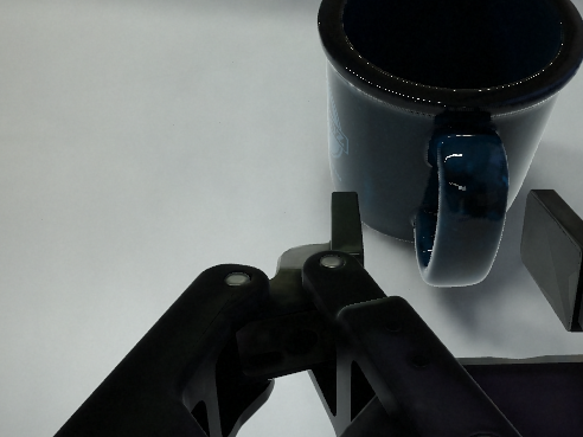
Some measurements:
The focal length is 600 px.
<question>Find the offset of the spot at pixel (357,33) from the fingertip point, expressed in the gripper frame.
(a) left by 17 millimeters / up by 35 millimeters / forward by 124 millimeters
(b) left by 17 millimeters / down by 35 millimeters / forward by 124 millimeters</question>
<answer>(a)</answer>
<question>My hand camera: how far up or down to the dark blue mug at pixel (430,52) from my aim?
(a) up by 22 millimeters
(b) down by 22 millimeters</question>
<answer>(a)</answer>
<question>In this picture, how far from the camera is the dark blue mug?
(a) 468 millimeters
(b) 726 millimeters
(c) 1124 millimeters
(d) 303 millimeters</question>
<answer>(d)</answer>
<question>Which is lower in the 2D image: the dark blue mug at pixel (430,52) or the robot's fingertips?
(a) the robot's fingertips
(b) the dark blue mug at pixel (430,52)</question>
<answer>(a)</answer>
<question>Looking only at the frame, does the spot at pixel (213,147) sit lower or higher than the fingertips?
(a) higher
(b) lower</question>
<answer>(a)</answer>
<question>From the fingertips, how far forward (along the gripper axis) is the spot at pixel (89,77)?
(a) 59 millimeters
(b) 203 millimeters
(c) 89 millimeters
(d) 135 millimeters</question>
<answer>(b)</answer>
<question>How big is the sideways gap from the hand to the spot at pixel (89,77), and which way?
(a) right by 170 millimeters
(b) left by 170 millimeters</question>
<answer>(b)</answer>
